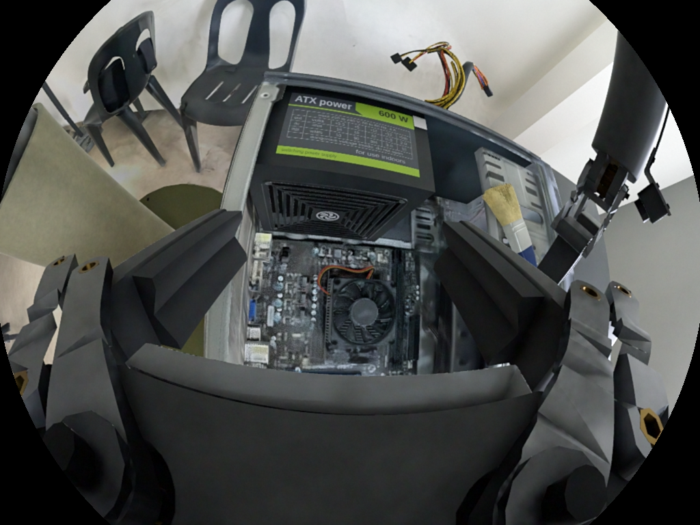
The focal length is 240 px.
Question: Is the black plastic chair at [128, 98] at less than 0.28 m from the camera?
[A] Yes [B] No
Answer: B

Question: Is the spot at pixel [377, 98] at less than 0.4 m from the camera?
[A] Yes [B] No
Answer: A

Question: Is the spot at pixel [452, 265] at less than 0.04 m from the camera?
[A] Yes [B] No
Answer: B

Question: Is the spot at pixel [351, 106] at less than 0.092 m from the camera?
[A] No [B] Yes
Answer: A

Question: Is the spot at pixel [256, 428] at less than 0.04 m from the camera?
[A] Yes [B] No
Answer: A

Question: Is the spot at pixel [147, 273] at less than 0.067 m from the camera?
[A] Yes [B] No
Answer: A

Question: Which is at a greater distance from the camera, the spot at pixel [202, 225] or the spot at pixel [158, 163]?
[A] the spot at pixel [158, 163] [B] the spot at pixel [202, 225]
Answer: A

